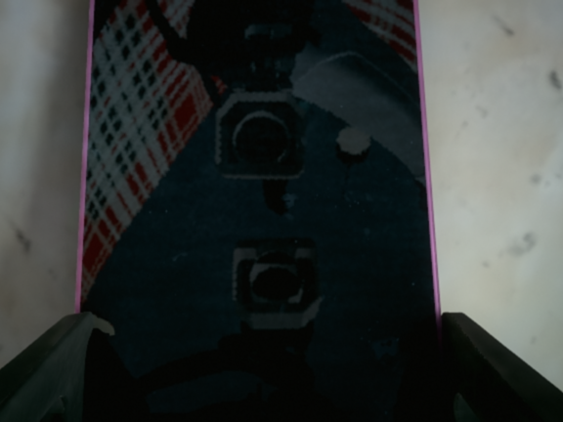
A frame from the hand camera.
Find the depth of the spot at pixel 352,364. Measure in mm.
100 mm
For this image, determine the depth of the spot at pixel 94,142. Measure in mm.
107 mm
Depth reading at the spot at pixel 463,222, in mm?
152 mm
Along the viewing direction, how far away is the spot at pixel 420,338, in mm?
102 mm
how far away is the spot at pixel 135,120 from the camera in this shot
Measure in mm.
108 mm
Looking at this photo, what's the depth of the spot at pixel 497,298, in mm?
154 mm
